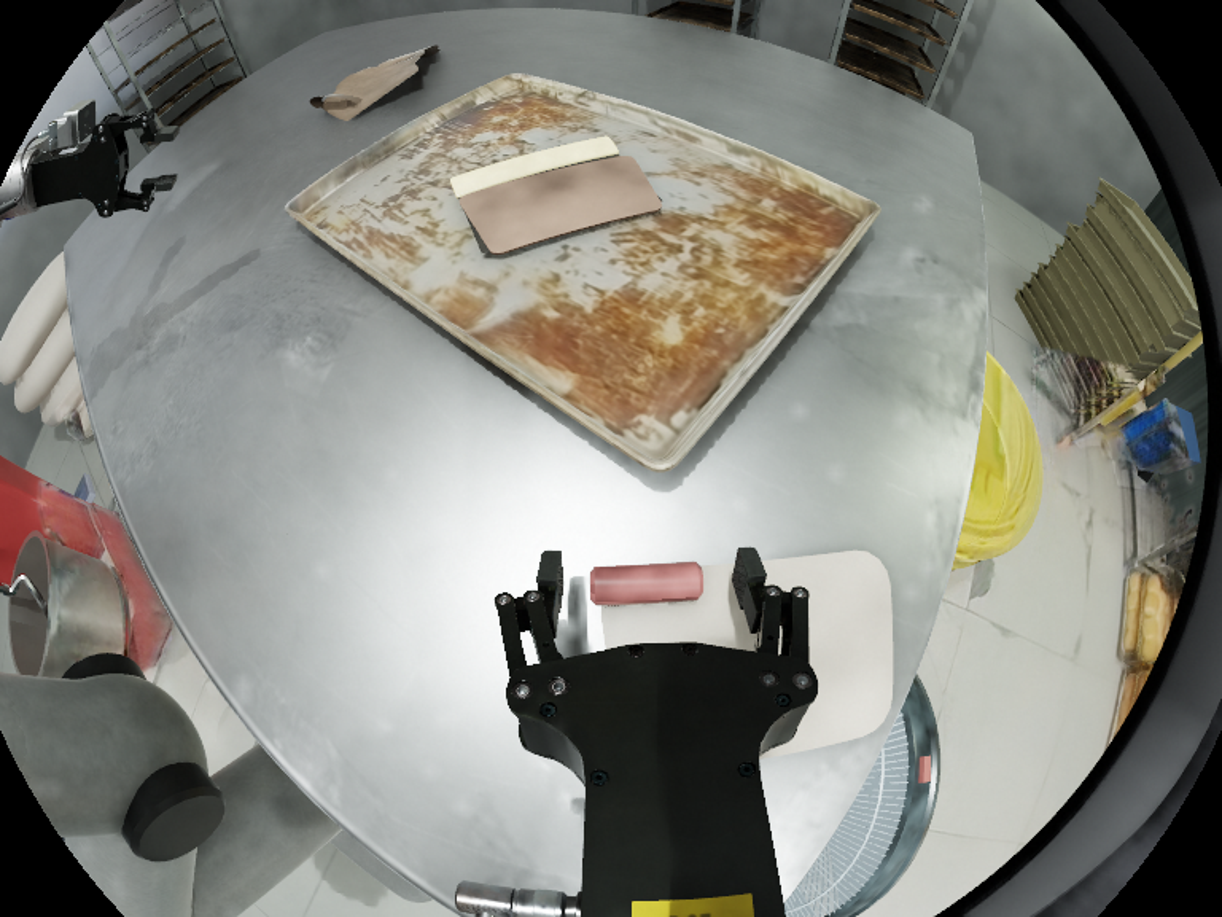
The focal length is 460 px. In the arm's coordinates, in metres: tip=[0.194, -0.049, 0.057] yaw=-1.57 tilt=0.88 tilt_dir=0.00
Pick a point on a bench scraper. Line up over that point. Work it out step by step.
Bench scraper: at (552, 155)
Going straight down, the gripper lands at: (646, 577)
Gap right in the picture ≈ -0.067 m
Gap up in the picture ≈ 0.347 m
Picture right, in the arm's axes = (cos(yaw), sin(yaw)) = (cos(-1.57), sin(-1.57)) = (0.001, -1.000)
Picture up, in the arm's axes = (-sin(yaw), cos(yaw)) = (1.000, 0.001)
Move = gap right × picture right + gap up × picture up = -0.067 × (0.001, -1.000) + 0.347 × (1.000, 0.001) = (0.347, 0.067) m
Goal = tip + move = (0.194, -0.049) + (0.347, 0.067) = (0.541, 0.018) m
Length of the move = √(0.347² + 0.067²) = 0.353 m
Lined up already (within 0.02 m)? 0.353 ≥ 0.02, so no
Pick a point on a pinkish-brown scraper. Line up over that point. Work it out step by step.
Pinkish-brown scraper: at (584, 204)
Going straight down, the gripper lands at: (646, 577)
Gap right in the picture ≈ -0.036 m
Gap up in the picture ≈ 0.274 m
Picture right, in the arm's axes = (cos(yaw), sin(yaw)) = (cos(-1.57), sin(-1.57)) = (0.001, -1.000)
Picture up, in the arm's axes = (-sin(yaw), cos(yaw)) = (1.000, 0.001)
Move = gap right × picture right + gap up × picture up = -0.036 × (0.001, -1.000) + 0.274 × (1.000, 0.001) = (0.274, 0.036) m
Goal = tip + move = (0.194, -0.049) + (0.274, 0.036) = (0.468, -0.013) m
Length of the move = √(0.274² + 0.036²) = 0.276 m
Lined up already (within 0.02 m)? 0.276 ≥ 0.02, so no
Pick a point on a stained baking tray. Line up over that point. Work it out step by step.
Stained baking tray: at (737, 263)
Going straight down, the gripper lands at: (646, 577)
Gap right in the picture ≈ 0.072 m
Gap up in the picture ≈ 0.211 m
Picture right, in the arm's axes = (cos(yaw), sin(yaw)) = (cos(-1.57), sin(-1.57)) = (0.001, -1.000)
Picture up, in the arm's axes = (-sin(yaw), cos(yaw)) = (1.000, 0.001)
Move = gap right × picture right + gap up × picture up = 0.072 × (0.001, -1.000) + 0.211 × (1.000, 0.001) = (0.211, -0.072) m
Goal = tip + move = (0.194, -0.049) + (0.211, -0.072) = (0.405, -0.121) m
Length of the move = √(0.211² + (-0.072)²) = 0.223 m
Lined up already (within 0.02 m)? 0.223 ≥ 0.02, so no
